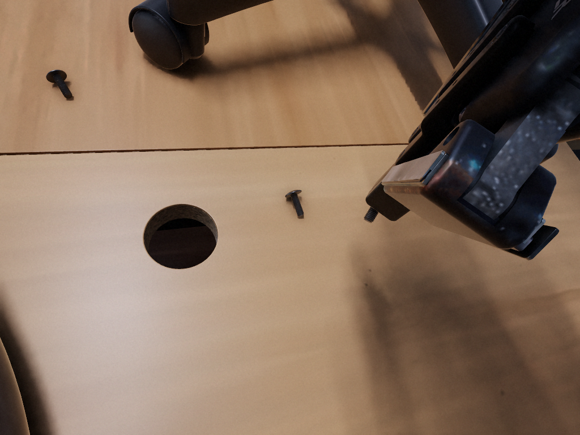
**Question:** what is distance of the surface at (171, 120) to the camera
Report lengths in millimetres.
**Answer:** 276 mm

**Question:** How far away does the surface at (568, 355) sit from the point where this was shot? Report lengths in millimetres.
**Answer:** 269 mm

**Question:** Order the surface at (572, 345) and the surface at (264, 15) by distance to the camera: which is closest?
**Answer:** the surface at (572, 345)

**Question:** Who's closer to the camera, the surface at (25, 190) or the surface at (388, 112)?
**Answer:** the surface at (25, 190)

**Question:** Estimate the real-world distance between the surface at (568, 355) and the surface at (25, 190). Report lengths in millimetres.
**Answer:** 453 mm

**Question:** How far is the surface at (61, 242) from where the picture was taken? Report lengths in millimetres.
**Answer:** 209 mm

